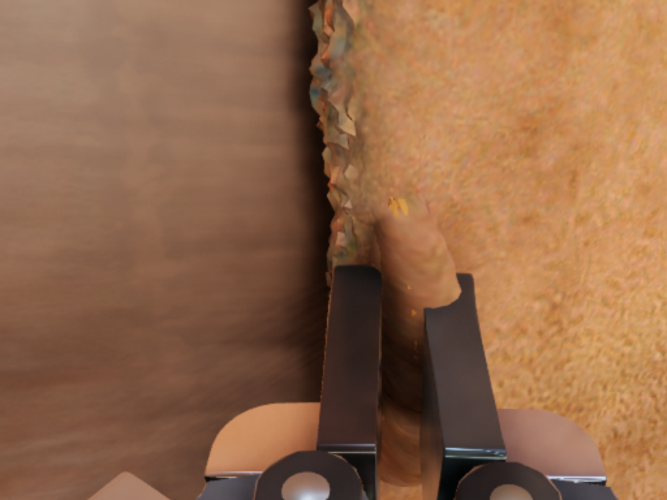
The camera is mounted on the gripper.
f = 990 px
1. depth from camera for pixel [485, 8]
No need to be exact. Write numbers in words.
Five inches.
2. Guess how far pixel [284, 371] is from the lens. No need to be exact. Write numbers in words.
Six inches.
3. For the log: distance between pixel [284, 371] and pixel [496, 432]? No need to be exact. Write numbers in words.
Two inches.
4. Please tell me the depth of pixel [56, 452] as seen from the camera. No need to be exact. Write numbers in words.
Five inches.
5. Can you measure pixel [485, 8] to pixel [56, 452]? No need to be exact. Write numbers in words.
Three inches.
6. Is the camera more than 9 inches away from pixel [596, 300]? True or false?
False.
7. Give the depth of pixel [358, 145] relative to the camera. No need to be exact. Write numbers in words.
Five inches.
